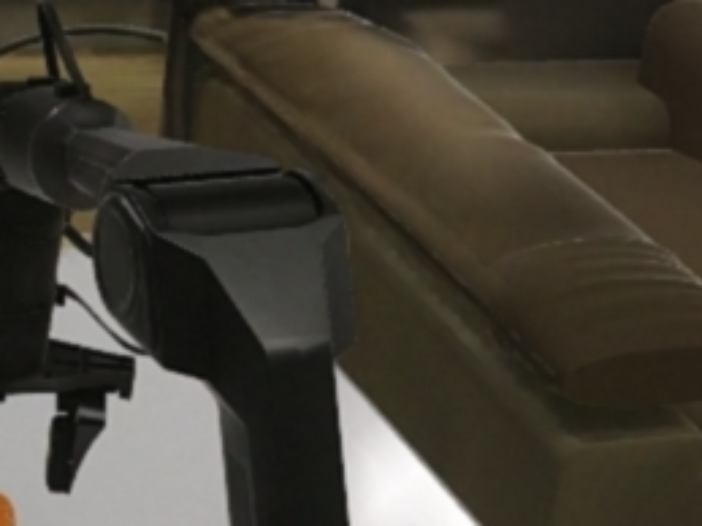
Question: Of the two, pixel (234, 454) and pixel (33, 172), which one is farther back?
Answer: pixel (33, 172)

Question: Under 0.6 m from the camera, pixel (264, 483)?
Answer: no

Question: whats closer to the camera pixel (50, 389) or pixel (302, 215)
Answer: pixel (302, 215)

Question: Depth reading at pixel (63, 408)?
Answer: ~1.238 m

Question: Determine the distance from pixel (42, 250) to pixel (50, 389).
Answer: ~0.090 m

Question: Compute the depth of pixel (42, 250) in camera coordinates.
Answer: ~1.170 m

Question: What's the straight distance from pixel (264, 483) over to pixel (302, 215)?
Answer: ~0.123 m

